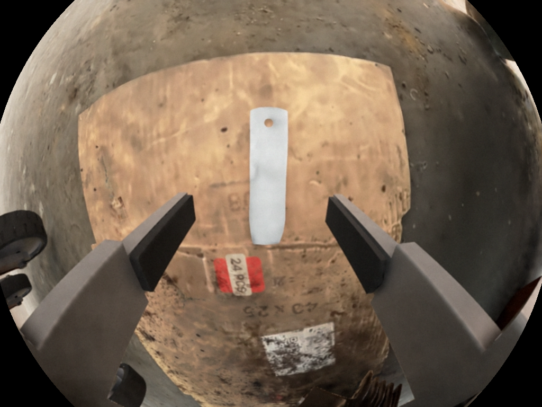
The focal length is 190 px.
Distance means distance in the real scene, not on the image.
the point at column 371, row 141 → the point at column 434, row 279 length - 7.0 in
line length the point at column 98, row 117 to the point at column 216, row 277 - 9.0 in
viewer distance to the point at column 371, row 141 - 6.7 in
the point at column 98, row 117 camera depth - 5.7 in
range to the point at column 434, row 279 - 1.0 in
